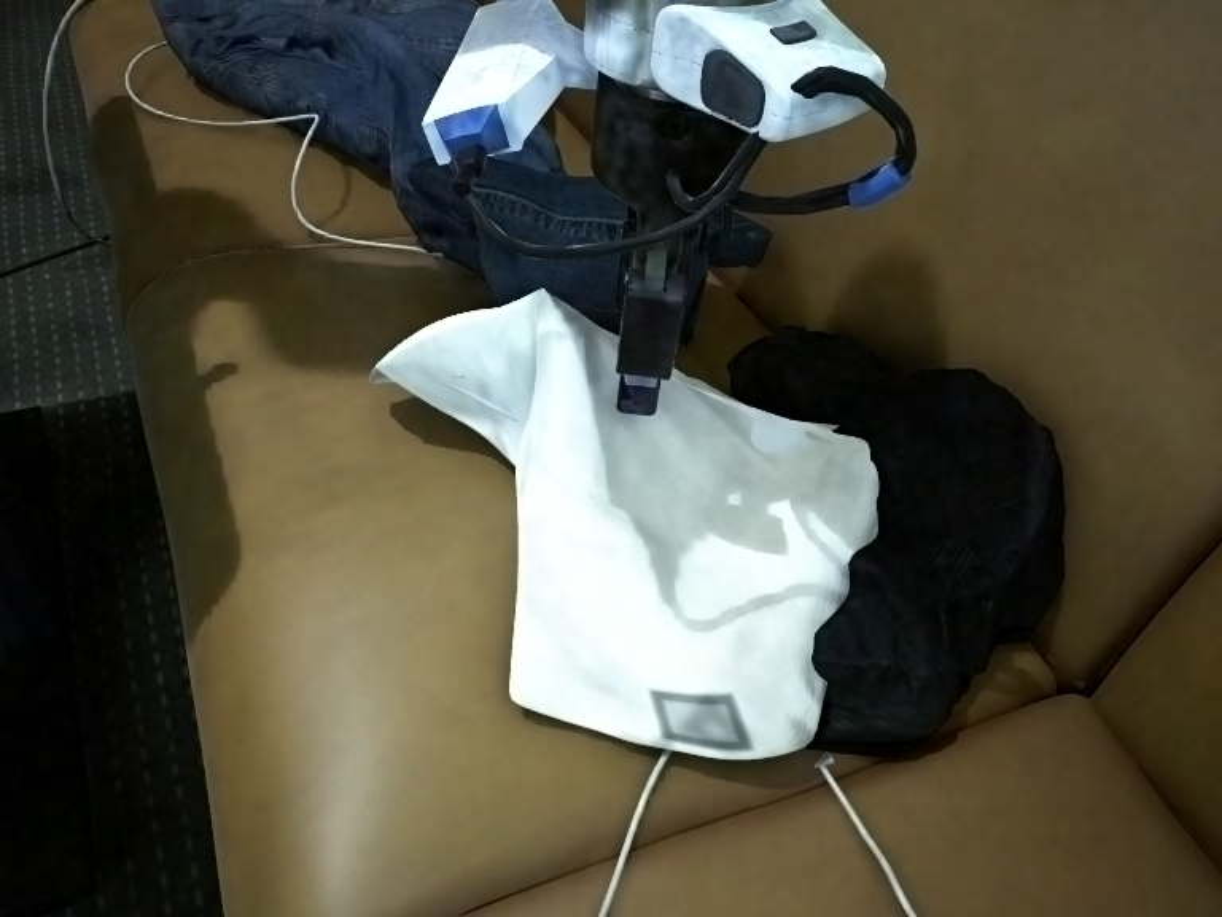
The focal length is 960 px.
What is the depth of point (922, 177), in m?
0.67
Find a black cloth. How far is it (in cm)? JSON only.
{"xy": [958, 484], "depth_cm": 58.4}
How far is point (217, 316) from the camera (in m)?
0.73
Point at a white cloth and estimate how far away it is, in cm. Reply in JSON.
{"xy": [640, 572], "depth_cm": 51.5}
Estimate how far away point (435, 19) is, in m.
1.00
